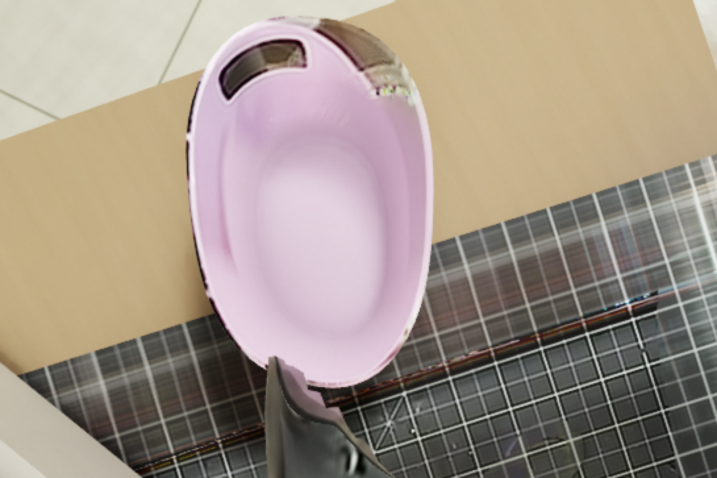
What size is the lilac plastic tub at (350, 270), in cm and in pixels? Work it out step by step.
Real size: about 15.3 cm
Edge pixels: (309, 16), (309, 384)
Size in the image = 384 - 16 = 368 px
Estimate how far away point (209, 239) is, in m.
0.27
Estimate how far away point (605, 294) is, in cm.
33.2
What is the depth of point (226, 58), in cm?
26.4
